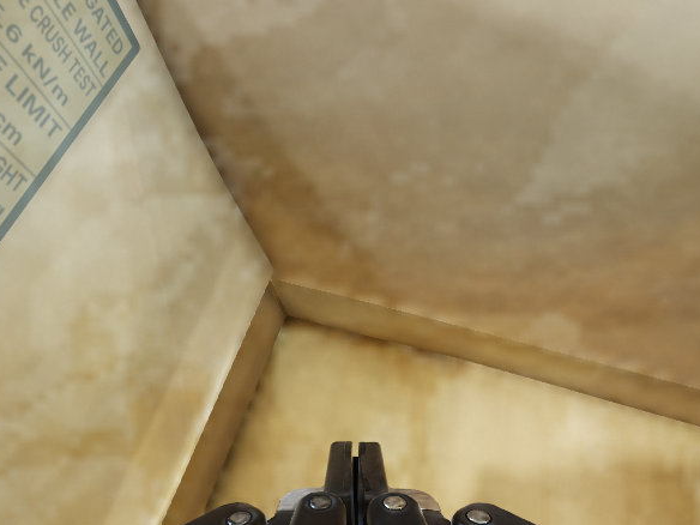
Question: So how far away from us is the surface at (x=212, y=481) in this picture? Measure in cm. Return JSON.
Answer: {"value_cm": 26.5}

Question: Please identify which of the surface at (x=579, y=155) and the surface at (x=240, y=375) is nearest the camera. Return JSON.
Answer: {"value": "surface at (x=579, y=155)"}

Question: Would you say the surface at (x=134, y=516) sits under 7 cm away from the camera? Return JSON.
Answer: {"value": false}

